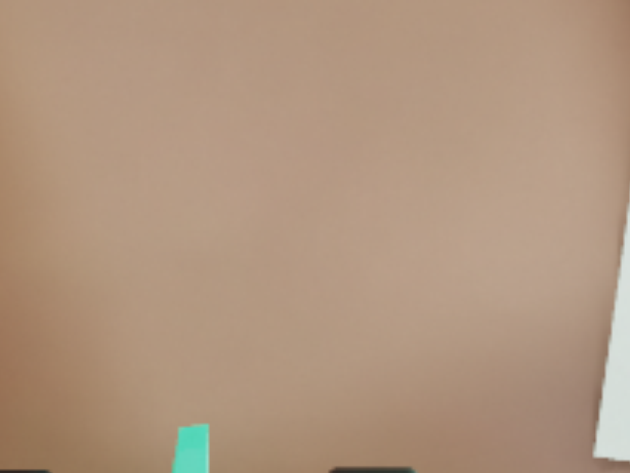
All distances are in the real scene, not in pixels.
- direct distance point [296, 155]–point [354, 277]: 1.3cm
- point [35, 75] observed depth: 15.9cm
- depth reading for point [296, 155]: 16.1cm
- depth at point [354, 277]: 16.2cm
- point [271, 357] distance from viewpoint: 16.1cm
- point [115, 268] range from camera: 15.9cm
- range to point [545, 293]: 16.4cm
